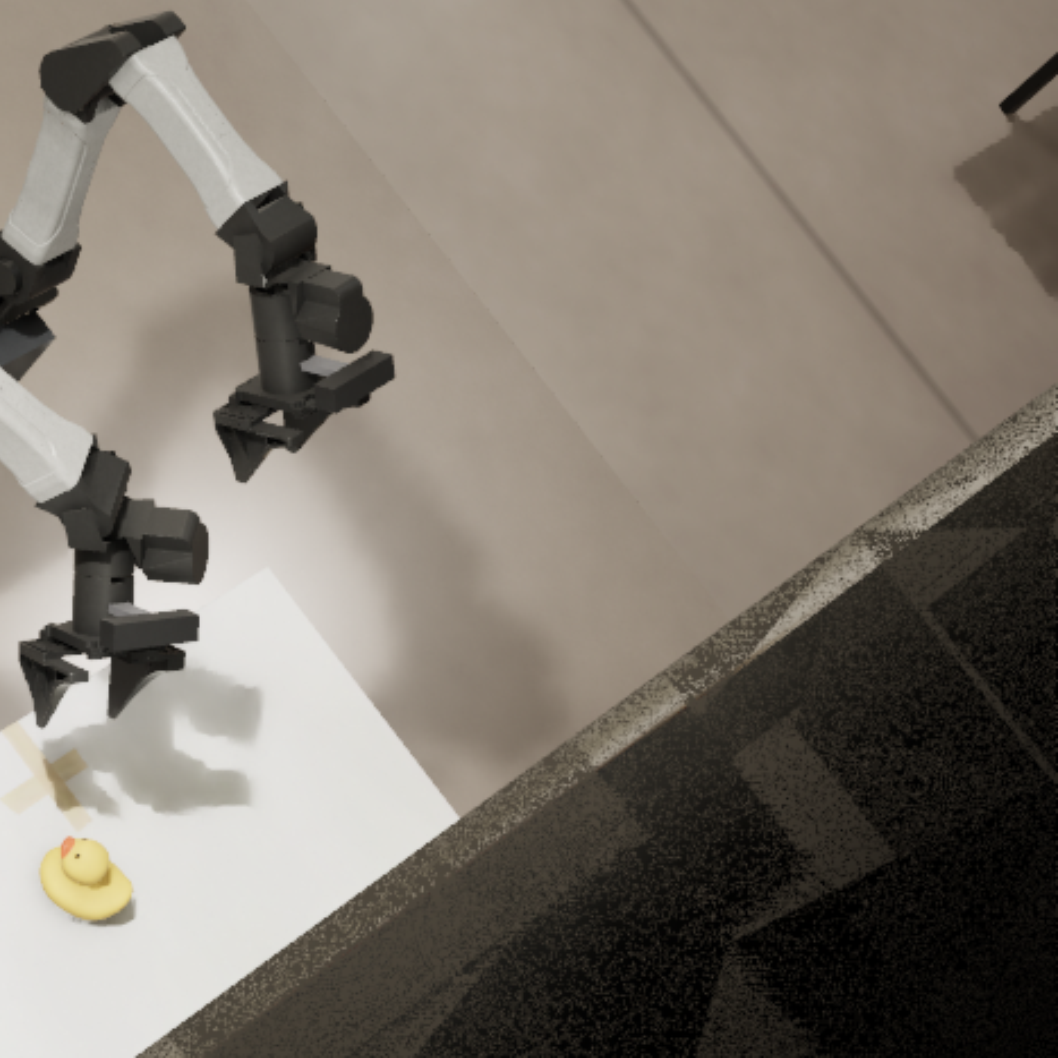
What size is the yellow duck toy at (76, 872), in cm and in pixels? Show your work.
Physical size ≈ 8.8 cm
Opposite edges: (58, 847), (109, 917)
Size in pixels = √((109 − 58)² + (917 − 847)²) = 87 px
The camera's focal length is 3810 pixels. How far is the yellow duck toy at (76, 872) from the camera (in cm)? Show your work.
Distance from the camera = focal length × physical size ÷ size in pixels = 3810 × 8.8 ÷ 87 = 385.4 cm
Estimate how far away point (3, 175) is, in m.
5.19
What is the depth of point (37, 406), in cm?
342.4
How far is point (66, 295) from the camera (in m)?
5.14
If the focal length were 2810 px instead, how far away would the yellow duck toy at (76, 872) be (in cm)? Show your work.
Distance from the camera = focal length × physical size ÷ size in pixels = 2810 × 8.8 ÷ 87 = 284.2 cm
